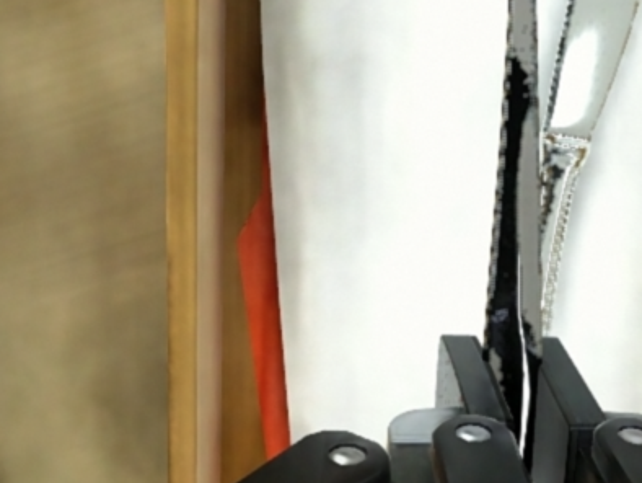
- Tell me the distance from the camera to point <623, 227>.
- 241 millimetres
- By how much does the camera's distance to point <429, 252> exceed its distance to point <199, 268>?
- 47 millimetres
- How far is point <180, 353> from where the picture was taken?
- 196 millimetres
- Tell me if point <491, 12> is beyond 410 millimetres from the camera. Return a boolean.
- false
- From where this photo was taken, how far away is point <331, 374>?
- 251 millimetres
- If you measured straight from point <180, 353> to point <587, 323> with a ruler, what would you get?
- 123 millimetres
